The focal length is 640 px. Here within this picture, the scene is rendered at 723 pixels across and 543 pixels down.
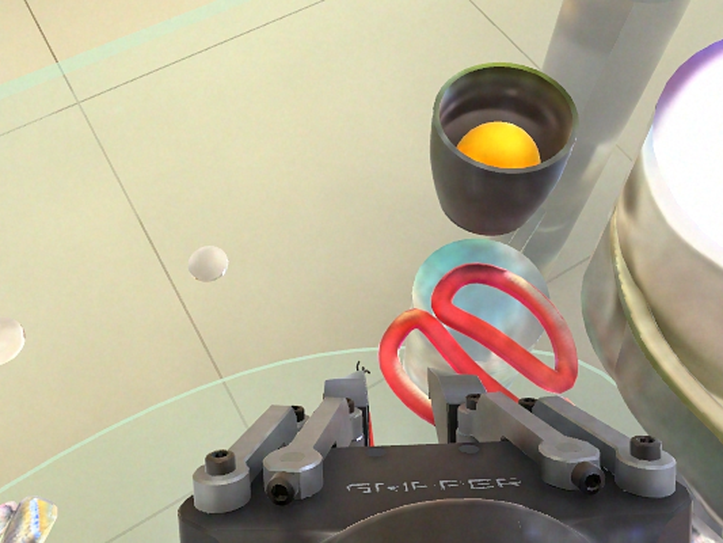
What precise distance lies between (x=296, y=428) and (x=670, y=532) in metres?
0.081

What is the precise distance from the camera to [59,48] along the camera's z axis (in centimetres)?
97.0

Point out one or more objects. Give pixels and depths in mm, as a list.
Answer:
- dark cup (522, 94): 291 mm
- red scissors (411, 397): 257 mm

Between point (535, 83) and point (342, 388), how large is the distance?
171mm

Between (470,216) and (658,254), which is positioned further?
(470,216)

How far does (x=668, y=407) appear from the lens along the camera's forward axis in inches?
8.74

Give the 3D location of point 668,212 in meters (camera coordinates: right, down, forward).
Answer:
(0.086, -0.016, 0.180)

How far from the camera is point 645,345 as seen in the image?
0.205 metres

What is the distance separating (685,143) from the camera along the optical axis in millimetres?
184

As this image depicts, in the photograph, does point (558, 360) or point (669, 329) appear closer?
point (669, 329)

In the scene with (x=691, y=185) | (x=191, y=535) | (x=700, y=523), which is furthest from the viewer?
(x=700, y=523)

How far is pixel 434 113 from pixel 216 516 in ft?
0.653

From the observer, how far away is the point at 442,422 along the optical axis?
0.184m

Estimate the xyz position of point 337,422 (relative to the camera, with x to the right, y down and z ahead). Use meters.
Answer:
(-0.005, 0.034, 0.145)

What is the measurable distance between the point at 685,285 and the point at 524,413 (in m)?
0.080

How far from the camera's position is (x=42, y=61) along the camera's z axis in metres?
0.957

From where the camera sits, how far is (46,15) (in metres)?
1.005

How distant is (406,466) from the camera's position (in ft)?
0.428
